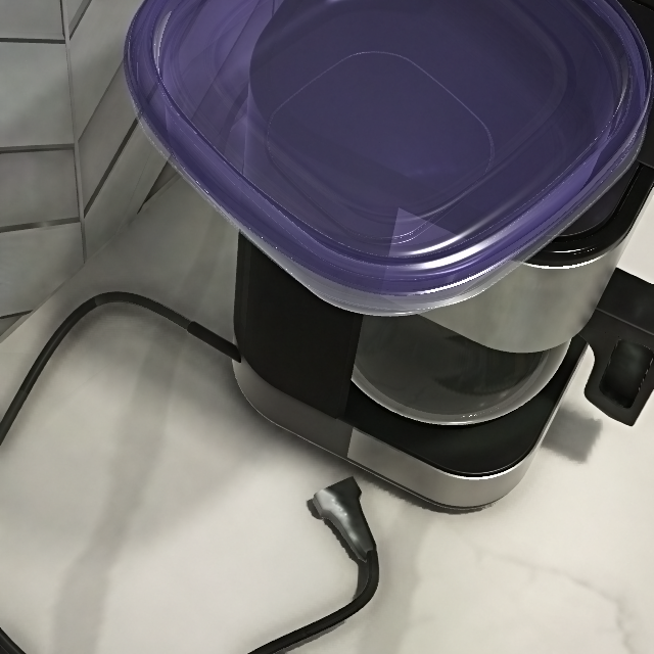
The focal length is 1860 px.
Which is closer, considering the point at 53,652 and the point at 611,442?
the point at 53,652

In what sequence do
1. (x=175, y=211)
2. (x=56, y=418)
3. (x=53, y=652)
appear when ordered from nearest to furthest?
1. (x=53, y=652)
2. (x=56, y=418)
3. (x=175, y=211)

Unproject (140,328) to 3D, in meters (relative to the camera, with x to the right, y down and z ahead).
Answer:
(-0.097, 0.001, 0.965)

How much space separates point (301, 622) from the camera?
0.895 meters

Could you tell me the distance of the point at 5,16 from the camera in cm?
76.2

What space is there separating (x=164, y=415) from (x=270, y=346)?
0.095m

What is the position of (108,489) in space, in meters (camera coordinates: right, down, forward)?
(-0.108, 0.081, 0.921)

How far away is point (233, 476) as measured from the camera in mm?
929

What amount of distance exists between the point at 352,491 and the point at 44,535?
152 mm

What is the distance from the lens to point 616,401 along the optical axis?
882 millimetres

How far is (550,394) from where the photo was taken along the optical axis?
0.912m

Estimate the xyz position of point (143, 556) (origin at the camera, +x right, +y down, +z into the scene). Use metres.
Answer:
(-0.089, 0.112, 0.905)

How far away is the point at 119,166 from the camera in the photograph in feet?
3.084

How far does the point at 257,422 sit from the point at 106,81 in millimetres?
192

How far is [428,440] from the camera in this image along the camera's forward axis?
895mm

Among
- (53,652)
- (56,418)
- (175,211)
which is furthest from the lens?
(175,211)

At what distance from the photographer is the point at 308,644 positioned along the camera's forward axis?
2.920 feet

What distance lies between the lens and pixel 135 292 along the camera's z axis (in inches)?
38.40

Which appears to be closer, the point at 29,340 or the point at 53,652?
the point at 53,652

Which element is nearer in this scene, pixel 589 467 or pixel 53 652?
pixel 53 652

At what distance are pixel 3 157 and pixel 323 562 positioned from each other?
0.251 metres

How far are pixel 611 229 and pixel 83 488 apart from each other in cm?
32.9

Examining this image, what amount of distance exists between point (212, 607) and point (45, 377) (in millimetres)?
150
